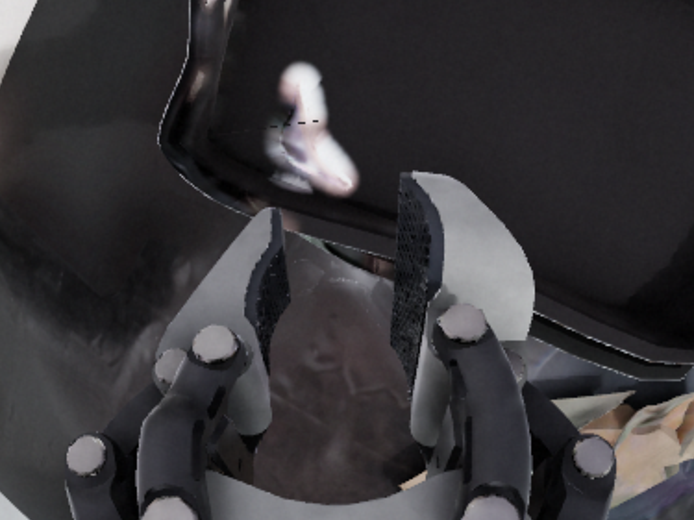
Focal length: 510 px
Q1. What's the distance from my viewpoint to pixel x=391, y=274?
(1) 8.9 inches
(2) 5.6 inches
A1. 1

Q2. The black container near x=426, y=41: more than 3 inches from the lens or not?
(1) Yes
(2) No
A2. 1

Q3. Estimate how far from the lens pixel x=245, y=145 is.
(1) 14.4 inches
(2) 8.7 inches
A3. 2

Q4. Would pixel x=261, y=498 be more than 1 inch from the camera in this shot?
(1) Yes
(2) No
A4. 1

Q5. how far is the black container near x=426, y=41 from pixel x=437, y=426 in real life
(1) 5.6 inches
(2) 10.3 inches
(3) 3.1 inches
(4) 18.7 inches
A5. 1

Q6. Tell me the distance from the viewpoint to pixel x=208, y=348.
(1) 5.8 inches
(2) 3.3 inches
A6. 2

